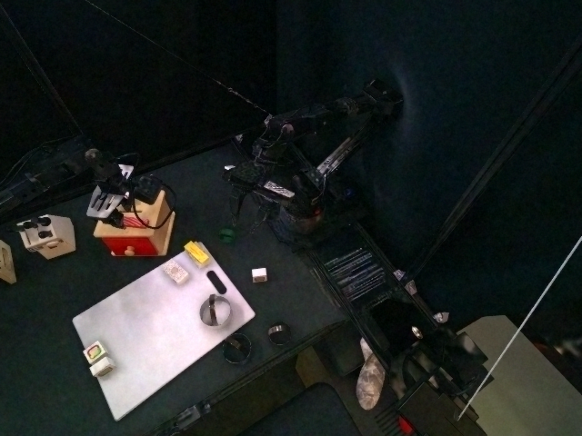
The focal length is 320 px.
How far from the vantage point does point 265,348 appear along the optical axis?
0.766 metres

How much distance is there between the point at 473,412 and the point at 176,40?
989 millimetres

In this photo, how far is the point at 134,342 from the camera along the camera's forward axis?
75.7 centimetres

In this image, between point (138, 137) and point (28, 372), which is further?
point (138, 137)

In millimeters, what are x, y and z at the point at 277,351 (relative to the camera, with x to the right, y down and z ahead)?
(-31, 317, 762)

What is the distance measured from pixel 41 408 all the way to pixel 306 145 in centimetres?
100.3

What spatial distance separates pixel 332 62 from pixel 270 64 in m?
0.290

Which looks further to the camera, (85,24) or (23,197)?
(85,24)

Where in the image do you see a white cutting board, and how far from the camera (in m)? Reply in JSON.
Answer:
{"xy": [145, 319], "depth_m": 0.789}

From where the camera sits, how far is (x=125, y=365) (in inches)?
28.69

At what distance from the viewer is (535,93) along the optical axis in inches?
16.97

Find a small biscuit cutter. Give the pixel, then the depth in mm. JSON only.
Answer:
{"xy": [279, 327], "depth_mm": 722}

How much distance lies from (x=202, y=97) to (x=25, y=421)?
91.4 centimetres

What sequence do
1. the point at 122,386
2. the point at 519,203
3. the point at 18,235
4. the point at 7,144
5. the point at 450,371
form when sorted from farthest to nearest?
the point at 18,235, the point at 7,144, the point at 122,386, the point at 450,371, the point at 519,203

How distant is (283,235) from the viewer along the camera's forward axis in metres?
0.914

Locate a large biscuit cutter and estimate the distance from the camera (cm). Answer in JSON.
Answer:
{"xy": [215, 322], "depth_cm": 73.8}

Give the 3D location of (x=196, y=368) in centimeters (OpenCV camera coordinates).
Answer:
(-21.7, 34.6, 73.6)

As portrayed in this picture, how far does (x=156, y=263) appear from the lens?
0.883 m

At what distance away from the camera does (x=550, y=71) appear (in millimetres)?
408

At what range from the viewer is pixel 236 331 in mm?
785
